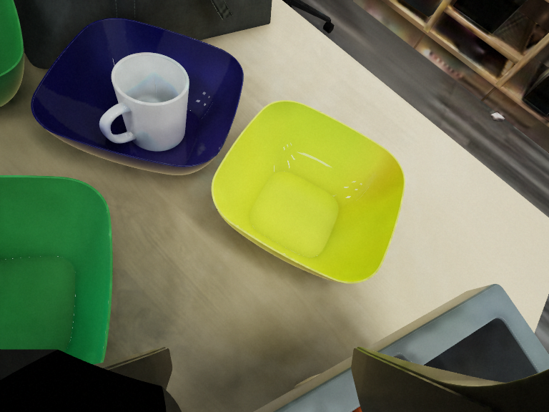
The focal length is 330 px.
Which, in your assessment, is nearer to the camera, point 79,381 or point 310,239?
point 79,381

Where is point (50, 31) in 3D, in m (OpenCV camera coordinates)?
(-0.281, -0.219, 0.411)

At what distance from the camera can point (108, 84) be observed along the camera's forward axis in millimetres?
420

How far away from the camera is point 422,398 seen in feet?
0.23

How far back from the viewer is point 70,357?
0.047 feet

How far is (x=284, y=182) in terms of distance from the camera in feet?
1.45

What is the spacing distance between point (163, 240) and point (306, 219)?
0.18 metres

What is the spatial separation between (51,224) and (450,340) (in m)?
0.36

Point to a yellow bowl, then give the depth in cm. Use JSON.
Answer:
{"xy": [307, 187], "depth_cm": 44.8}

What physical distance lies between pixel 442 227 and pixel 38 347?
0.50 metres

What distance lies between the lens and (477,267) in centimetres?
46.1

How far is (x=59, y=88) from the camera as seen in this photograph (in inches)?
13.98

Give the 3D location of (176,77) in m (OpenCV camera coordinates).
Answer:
(-0.117, -0.152, 0.389)

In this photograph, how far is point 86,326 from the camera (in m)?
0.30

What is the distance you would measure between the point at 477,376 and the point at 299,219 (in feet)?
0.78

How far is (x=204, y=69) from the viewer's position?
43.6cm

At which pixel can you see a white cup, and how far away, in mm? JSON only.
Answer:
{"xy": [162, 122], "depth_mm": 368}

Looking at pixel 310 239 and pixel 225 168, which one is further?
pixel 310 239

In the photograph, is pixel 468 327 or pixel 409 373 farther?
pixel 468 327
